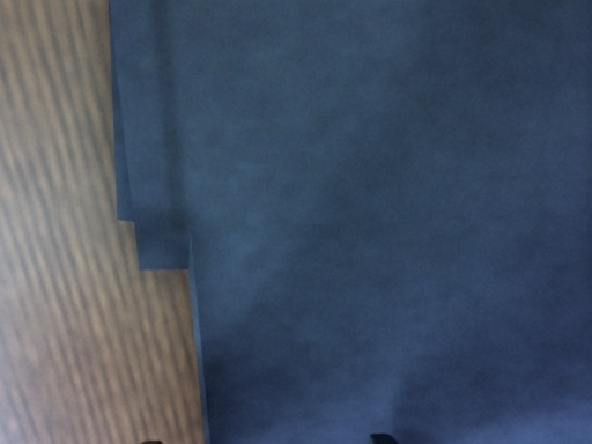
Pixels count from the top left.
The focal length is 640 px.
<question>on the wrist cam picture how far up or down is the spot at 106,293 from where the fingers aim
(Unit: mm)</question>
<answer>up 24</answer>
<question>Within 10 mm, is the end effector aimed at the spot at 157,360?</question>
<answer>No</answer>
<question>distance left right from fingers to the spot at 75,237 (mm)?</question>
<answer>left 28</answer>
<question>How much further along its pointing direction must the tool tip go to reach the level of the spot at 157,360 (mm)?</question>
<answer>12</answer>
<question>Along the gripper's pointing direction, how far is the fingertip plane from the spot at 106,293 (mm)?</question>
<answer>12</answer>
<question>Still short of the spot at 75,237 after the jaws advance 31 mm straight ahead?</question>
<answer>No</answer>
